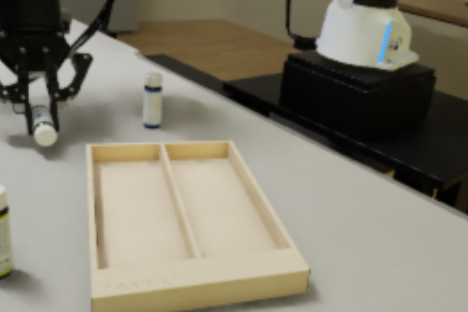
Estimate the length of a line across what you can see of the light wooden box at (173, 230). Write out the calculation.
Real span ≈ 17.7 cm
Edges: (89, 234), (283, 227)
Span in the image = √((283 − 89)² + (234 − 227)²) = 194 px
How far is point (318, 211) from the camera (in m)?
0.607
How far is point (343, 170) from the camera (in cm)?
71.9
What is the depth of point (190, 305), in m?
0.425
